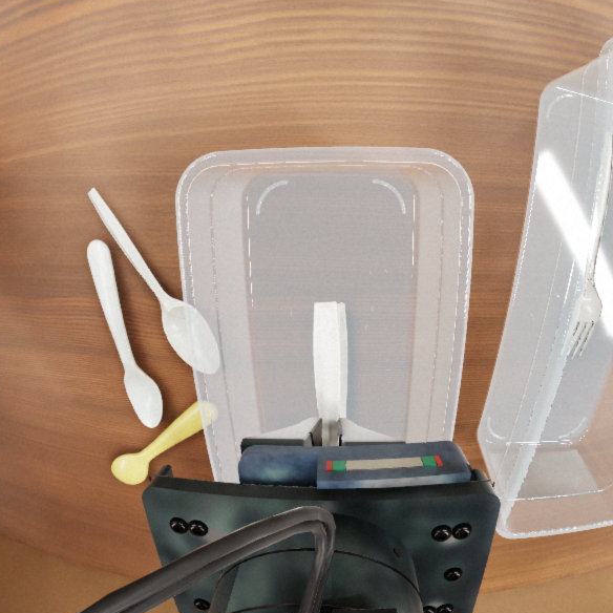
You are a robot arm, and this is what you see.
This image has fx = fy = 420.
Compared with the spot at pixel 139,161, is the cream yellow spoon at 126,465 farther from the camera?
Yep
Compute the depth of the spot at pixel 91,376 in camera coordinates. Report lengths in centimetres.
33.5cm
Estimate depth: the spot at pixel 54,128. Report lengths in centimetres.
26.6cm
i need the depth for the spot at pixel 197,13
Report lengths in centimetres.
23.1cm
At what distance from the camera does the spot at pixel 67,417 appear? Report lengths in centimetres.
35.6cm
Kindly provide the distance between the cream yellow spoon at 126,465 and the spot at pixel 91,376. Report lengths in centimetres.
9.0cm
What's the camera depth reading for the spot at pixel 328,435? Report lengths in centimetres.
19.9cm
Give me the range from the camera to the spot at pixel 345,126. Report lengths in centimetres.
25.0cm
